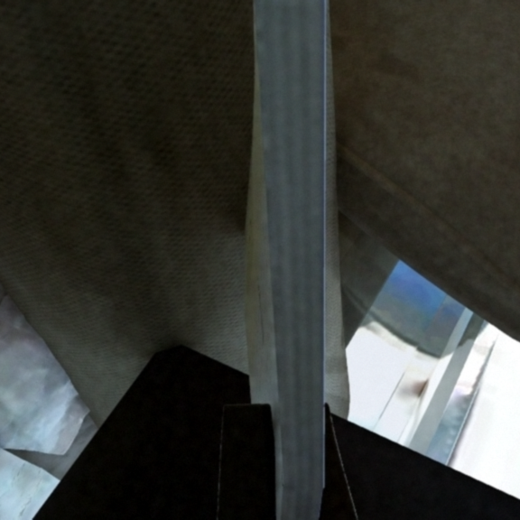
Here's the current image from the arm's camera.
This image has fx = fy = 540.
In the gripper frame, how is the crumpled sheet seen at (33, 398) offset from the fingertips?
14.8 cm to the left, 19.0 cm down, 24.4 cm forward.

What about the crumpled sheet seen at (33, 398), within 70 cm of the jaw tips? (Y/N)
Y.

